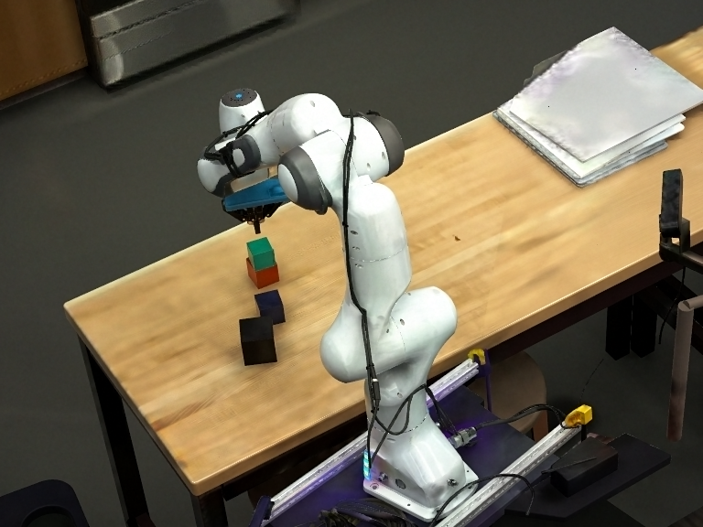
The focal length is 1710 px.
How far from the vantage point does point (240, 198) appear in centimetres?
327.1

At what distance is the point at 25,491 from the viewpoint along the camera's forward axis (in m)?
3.832

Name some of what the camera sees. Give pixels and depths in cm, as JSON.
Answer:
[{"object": "dark blue block", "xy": [263, 305], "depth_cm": 346.6}, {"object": "red block", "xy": [259, 278], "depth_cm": 355.5}, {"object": "black block", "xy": [263, 337], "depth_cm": 337.3}, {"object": "white slab", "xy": [658, 137], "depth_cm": 381.0}, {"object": "green block", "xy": [261, 254], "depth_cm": 351.5}]

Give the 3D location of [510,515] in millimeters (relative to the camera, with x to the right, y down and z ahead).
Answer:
(290, 460, 3116)

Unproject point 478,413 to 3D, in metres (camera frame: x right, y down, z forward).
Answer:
(0.243, 0.287, 3.276)

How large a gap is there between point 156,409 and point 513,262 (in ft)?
2.672

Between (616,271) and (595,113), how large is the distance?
0.481 meters

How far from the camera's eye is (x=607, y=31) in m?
4.090

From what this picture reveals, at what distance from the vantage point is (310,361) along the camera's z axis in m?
3.410

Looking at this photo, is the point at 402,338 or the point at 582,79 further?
the point at 582,79

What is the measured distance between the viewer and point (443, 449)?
308.6cm

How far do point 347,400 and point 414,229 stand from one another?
510 millimetres

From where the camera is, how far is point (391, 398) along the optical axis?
299.9 cm

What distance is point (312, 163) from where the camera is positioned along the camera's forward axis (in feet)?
9.120

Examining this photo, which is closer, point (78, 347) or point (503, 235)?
point (503, 235)

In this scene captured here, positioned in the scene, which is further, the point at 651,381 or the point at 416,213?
the point at 651,381

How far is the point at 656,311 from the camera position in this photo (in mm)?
4444

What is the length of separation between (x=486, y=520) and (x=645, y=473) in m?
0.318
